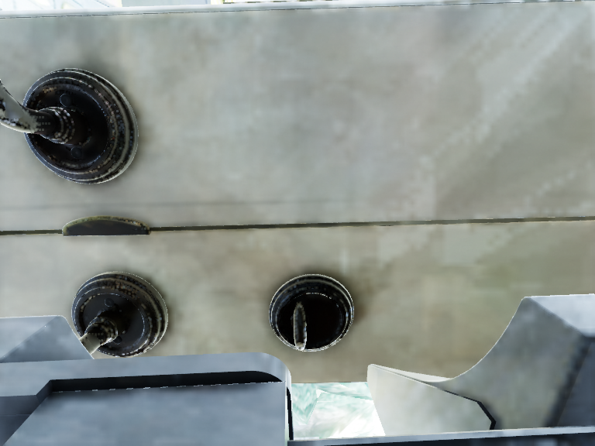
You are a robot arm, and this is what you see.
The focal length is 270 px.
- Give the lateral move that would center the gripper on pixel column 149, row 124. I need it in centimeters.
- left by 9 cm
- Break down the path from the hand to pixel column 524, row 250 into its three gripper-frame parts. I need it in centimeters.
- right by 16 cm, up by 4 cm and forward by 6 cm
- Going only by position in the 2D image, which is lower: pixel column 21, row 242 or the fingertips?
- the fingertips
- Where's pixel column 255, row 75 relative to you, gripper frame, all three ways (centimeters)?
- left by 2 cm, up by 15 cm and forward by 8 cm
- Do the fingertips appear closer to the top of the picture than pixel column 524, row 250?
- no
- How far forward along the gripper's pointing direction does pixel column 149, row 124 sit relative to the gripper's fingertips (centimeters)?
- around 8 cm
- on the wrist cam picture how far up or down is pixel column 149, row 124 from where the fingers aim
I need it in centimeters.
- up by 13 cm
